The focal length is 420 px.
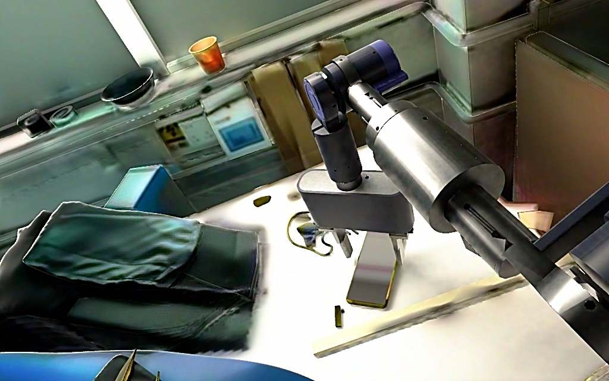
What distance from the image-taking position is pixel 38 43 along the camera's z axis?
1107 mm

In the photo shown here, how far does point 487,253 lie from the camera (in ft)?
0.984

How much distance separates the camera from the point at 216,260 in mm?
759

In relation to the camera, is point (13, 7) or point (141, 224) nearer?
point (141, 224)

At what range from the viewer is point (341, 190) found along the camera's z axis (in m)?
0.583

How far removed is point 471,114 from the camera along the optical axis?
102.2cm

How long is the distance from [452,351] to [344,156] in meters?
0.306

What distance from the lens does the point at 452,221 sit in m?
0.331

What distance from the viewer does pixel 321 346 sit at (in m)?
0.635

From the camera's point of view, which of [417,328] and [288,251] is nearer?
[417,328]

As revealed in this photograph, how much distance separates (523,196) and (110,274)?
0.995 m

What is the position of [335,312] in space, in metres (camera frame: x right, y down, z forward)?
(0.050, 0.193, 0.670)

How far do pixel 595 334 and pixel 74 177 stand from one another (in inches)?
49.93

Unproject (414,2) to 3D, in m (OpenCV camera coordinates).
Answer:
(0.265, -0.454, 1.021)

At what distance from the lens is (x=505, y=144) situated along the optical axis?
109.7 cm

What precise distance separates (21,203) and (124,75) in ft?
1.626

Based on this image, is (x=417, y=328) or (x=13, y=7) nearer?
(x=417, y=328)
